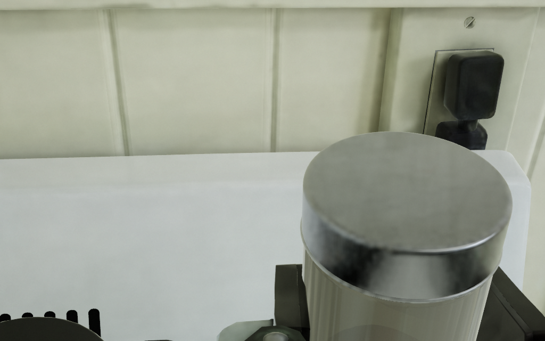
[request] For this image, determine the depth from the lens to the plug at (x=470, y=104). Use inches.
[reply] approx. 13.4 inches
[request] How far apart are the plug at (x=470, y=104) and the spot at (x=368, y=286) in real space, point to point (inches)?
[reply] approx. 9.3 inches
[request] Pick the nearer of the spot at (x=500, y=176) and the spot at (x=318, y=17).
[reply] the spot at (x=500, y=176)
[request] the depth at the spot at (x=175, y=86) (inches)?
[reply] approx. 13.7 inches
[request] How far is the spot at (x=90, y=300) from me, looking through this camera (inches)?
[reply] approx. 12.8 inches
